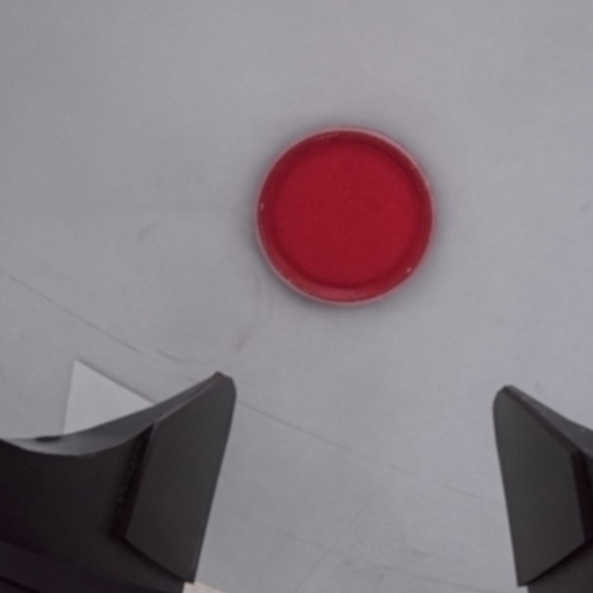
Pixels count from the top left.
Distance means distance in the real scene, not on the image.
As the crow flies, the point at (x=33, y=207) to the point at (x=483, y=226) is 10 inches.
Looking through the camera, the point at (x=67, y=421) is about 11 inches away.
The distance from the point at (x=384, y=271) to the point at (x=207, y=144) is 4 inches.
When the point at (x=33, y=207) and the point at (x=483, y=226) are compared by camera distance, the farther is the point at (x=33, y=207).
